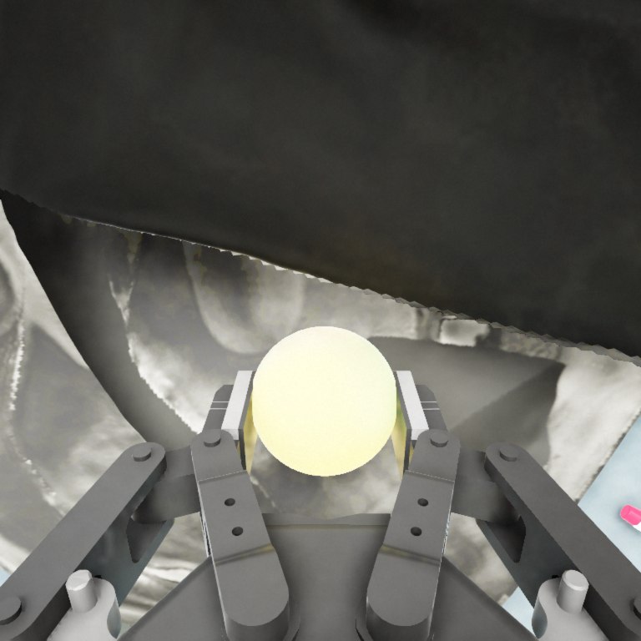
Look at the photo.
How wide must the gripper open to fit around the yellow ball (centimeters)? Around 4.7 centimeters.
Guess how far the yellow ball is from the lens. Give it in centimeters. Around 15.9 centimeters.
